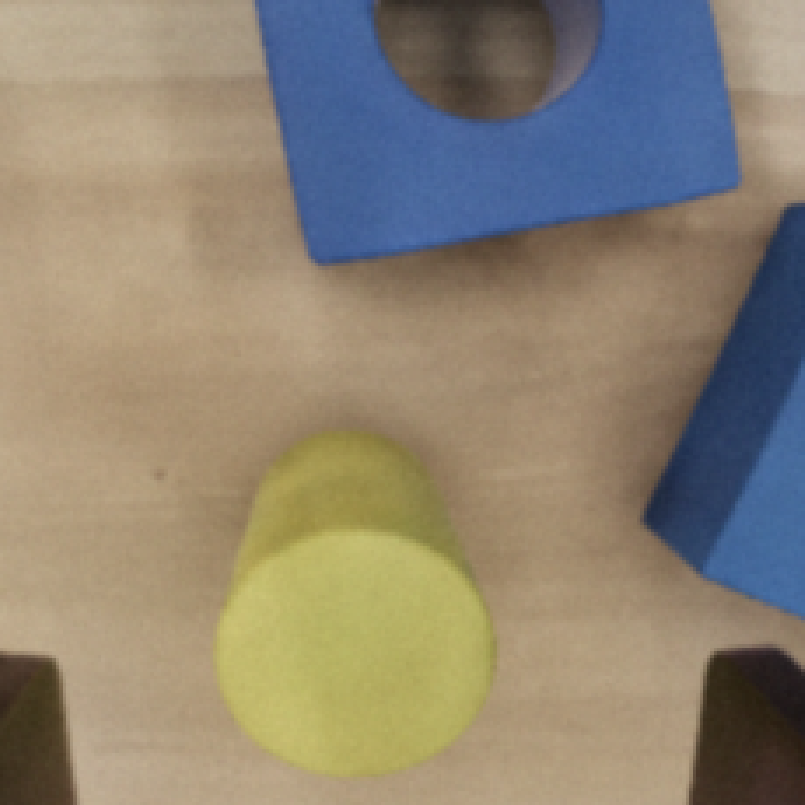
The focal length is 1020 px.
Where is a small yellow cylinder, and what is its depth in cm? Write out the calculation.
Location: (348, 551)
Edge pixels: (235, 569), (496, 648)
Size in pixels = sqrt((496 - 235)^2 + (648 - 569)^2) = 273 px
True size: about 3.7 cm
Distance = focal length * true size / size in pixels = 1020 * 3.7 / 273 = 13.8 cm
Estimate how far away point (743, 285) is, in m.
0.203
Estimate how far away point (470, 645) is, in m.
0.133
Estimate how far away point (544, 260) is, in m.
0.202
